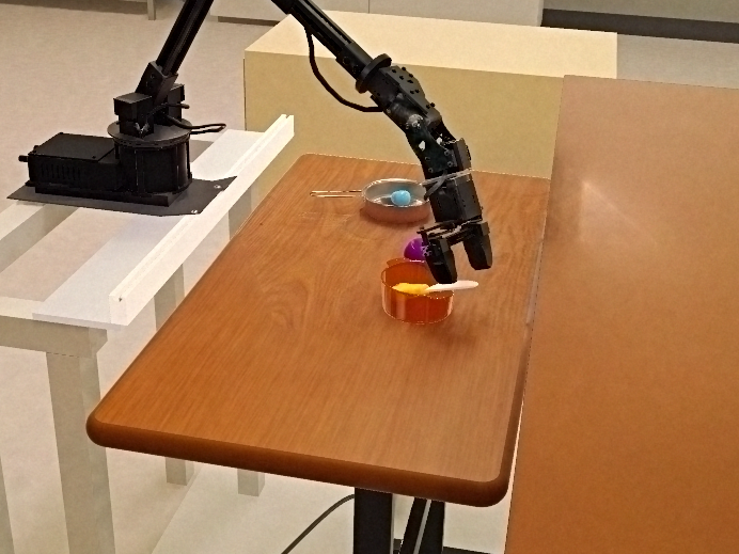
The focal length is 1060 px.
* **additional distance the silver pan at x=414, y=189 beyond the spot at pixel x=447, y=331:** 12.4 inches
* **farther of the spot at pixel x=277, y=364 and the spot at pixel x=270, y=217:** The spot at pixel x=270, y=217
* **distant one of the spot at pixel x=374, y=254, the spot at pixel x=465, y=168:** The spot at pixel x=374, y=254
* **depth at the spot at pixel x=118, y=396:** 40.4 inches
